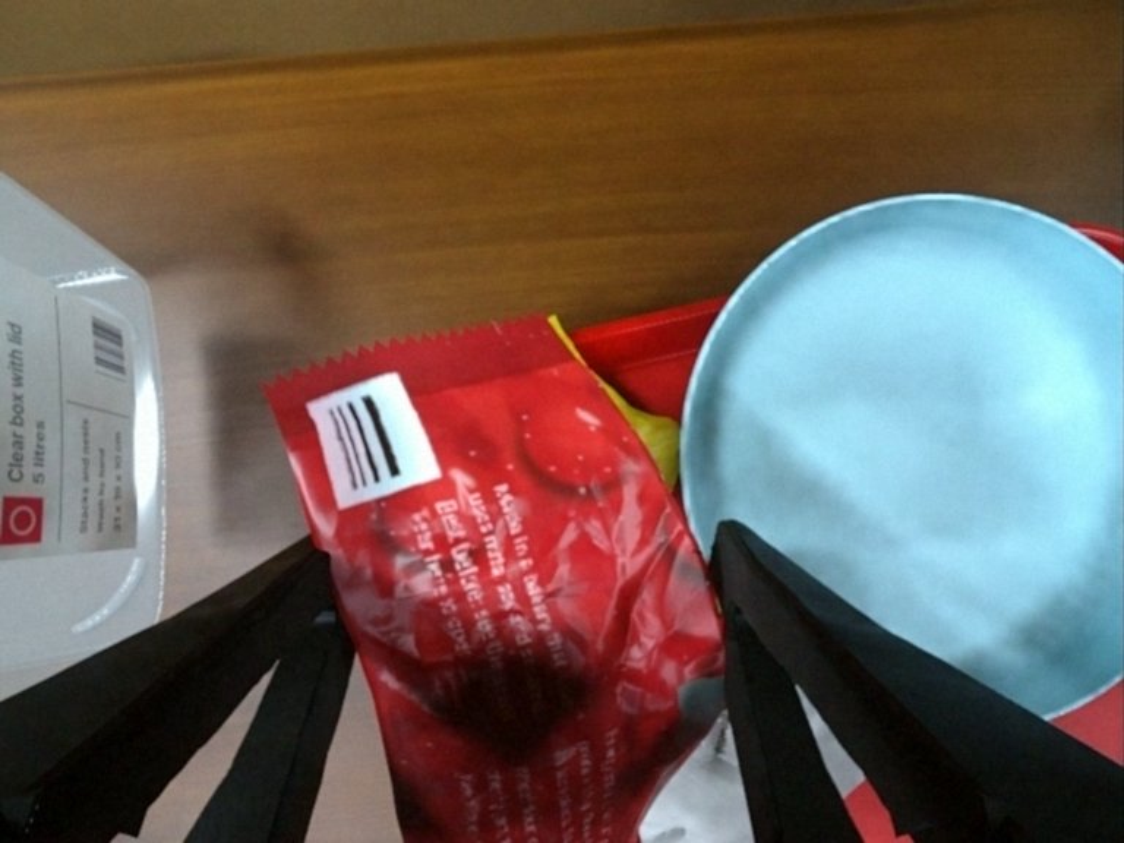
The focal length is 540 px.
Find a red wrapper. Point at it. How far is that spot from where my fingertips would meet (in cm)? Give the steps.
Where the fingertips would meet: pixel (538, 549), depth ≈ 9.5 cm
Red wrapper: pixel (534, 504), depth ≈ 8.3 cm
Ahead = object depth − fingertip depth = 8.3 − 9.5 = -1.2 cm
Right of the fingertips ≈ 0.0 cm
Down from the fingertips ≈ -1.0 cm
Distance = √(ahead² + right² + down²) = √((-1.2)² + 0.0² + (-1.0)²) = 1.6 cm
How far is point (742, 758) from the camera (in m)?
0.080
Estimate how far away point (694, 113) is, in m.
0.245
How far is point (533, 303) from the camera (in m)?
0.231
